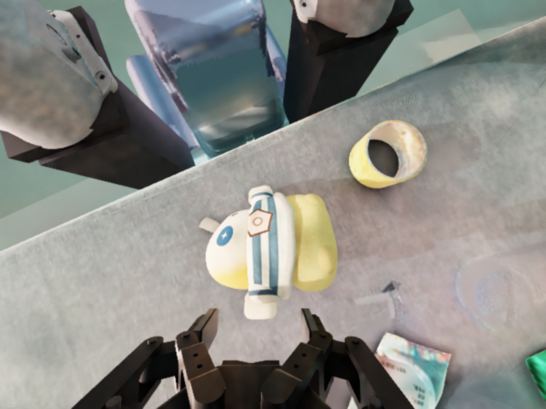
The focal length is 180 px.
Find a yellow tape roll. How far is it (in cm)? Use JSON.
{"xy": [404, 138], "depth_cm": 27.2}
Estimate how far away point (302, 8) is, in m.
0.296
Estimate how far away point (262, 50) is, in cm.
36.2
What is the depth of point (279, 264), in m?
0.175
